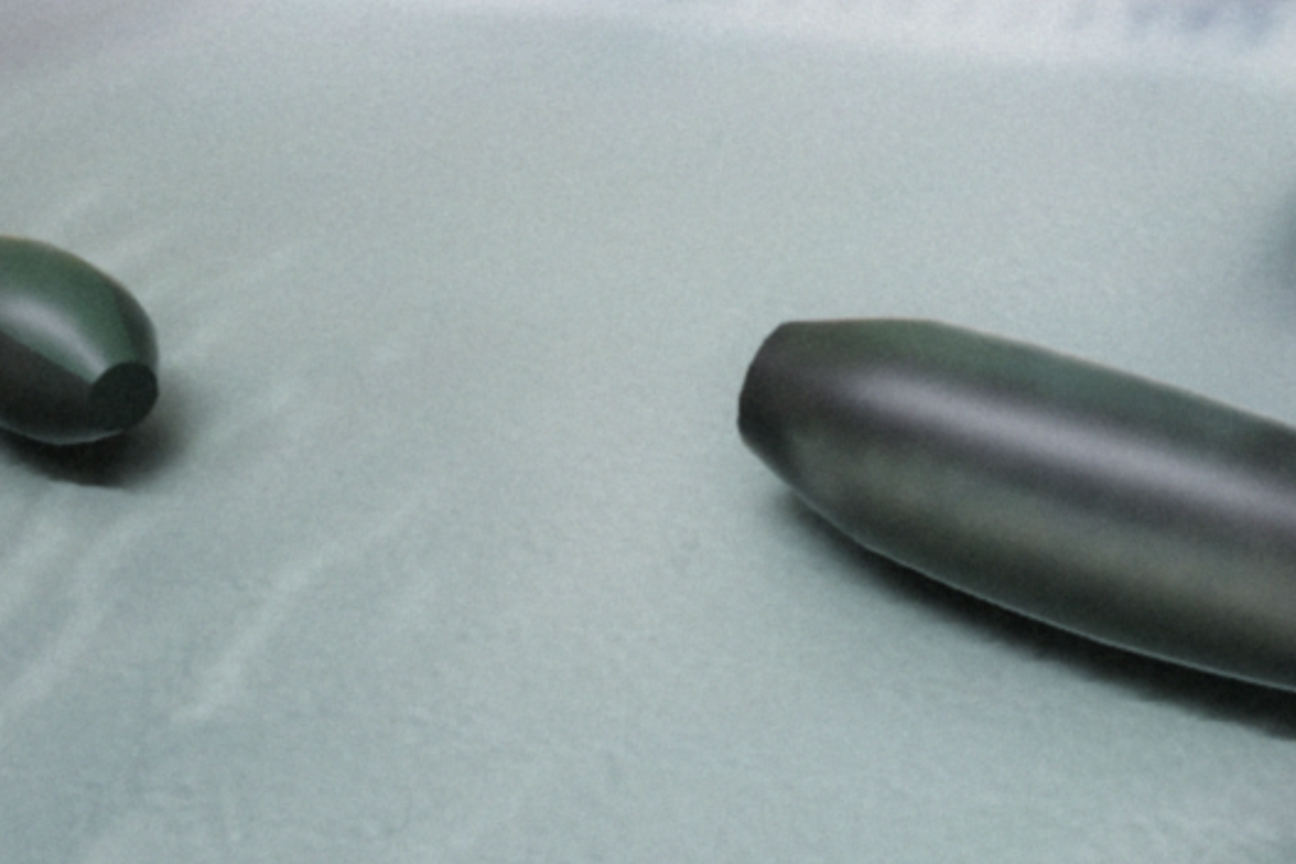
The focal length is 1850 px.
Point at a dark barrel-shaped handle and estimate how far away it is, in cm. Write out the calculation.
Position in the image: (938, 406)
Endpoints: (1129, 650), (1214, 395)
Apparent size = sqrt((1214 - 1129)^2 + (650 - 395)^2) = 269 px
Physical size ≈ 3.1 cm
Depth = focal length * physical size / apparent size = 1850 * 3.1 / 269 = 21.3 cm
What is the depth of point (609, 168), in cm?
30.7
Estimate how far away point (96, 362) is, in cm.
23.7
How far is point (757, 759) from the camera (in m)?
0.209
